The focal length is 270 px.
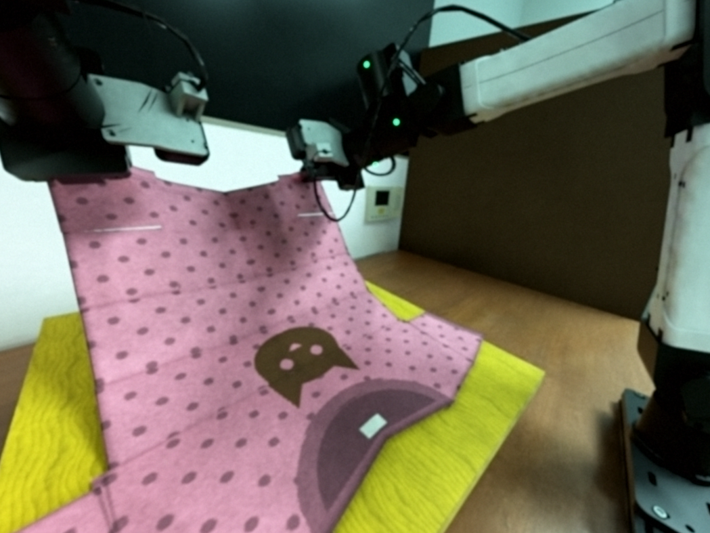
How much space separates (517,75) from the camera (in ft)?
0.84

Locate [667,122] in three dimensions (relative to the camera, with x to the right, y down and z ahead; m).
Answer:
(0.310, -0.142, 0.230)

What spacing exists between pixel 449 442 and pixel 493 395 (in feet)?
0.29

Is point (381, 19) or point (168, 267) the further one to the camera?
point (381, 19)

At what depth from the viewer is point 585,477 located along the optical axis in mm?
285

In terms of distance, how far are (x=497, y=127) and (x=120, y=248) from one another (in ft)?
3.06

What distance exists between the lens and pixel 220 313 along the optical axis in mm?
342

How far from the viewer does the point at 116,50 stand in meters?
0.45

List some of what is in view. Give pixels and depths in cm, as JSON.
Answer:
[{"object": "board", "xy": [451, 454], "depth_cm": 22.7}]

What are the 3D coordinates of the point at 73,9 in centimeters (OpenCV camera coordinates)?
(-38.2, -35.6, 40.7)

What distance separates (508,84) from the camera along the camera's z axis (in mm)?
264

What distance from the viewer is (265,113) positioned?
619mm

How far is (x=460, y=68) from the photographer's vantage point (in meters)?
0.28

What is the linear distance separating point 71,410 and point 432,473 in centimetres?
31.4

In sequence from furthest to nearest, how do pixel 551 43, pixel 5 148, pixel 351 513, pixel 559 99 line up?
pixel 559 99, pixel 551 43, pixel 5 148, pixel 351 513

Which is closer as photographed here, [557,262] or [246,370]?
[246,370]

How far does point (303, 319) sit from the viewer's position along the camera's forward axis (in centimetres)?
38.4

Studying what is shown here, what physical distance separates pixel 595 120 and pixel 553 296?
485mm
